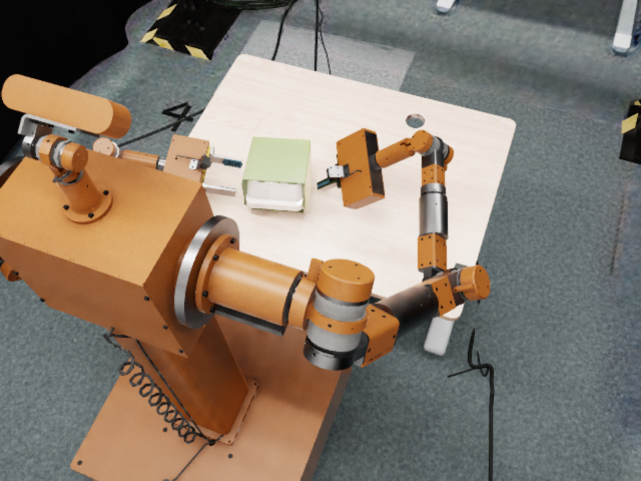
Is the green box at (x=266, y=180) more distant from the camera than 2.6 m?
No
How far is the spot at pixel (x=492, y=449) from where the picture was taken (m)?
Approx. 1.81 m
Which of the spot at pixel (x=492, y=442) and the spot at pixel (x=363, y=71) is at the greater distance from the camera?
The spot at pixel (x=363, y=71)
